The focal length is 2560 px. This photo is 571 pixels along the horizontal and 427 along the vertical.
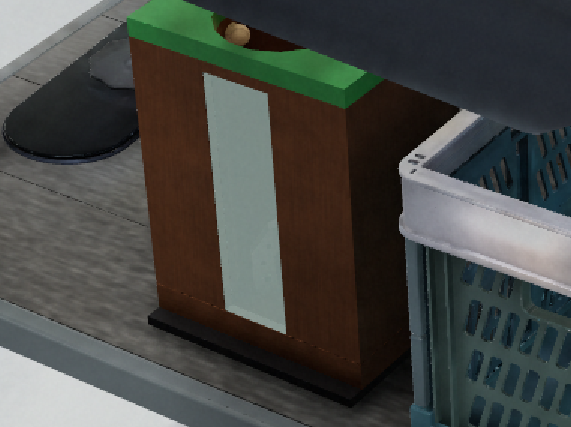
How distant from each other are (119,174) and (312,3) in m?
0.88

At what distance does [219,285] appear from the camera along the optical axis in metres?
1.23

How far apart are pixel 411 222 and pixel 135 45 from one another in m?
0.17

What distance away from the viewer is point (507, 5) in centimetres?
51.0

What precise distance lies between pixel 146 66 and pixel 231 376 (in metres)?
0.16

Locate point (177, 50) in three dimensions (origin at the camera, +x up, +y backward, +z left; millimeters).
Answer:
(74, -1165, 49)

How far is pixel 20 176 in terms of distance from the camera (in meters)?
1.39

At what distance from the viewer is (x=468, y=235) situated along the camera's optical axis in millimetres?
1084

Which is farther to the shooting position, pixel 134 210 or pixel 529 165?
pixel 134 210

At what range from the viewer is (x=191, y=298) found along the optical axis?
124.8 cm

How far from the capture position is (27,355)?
1285 mm

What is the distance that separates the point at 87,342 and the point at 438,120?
213mm

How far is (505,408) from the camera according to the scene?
1133mm

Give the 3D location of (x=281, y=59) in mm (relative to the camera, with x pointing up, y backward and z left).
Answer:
(68, -1135, 2)

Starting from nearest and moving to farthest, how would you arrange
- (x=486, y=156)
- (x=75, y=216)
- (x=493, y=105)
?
(x=493, y=105) → (x=486, y=156) → (x=75, y=216)

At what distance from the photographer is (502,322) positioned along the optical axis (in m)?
1.11

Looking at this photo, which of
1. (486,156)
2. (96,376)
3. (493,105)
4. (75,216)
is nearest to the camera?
(493,105)

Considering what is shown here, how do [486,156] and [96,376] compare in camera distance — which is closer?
[486,156]

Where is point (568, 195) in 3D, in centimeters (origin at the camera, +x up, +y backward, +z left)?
(0.9, -121.5, -13.4)

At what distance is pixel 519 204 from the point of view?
1.06 meters

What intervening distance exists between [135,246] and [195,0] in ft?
2.67

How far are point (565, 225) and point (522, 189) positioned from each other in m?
0.13
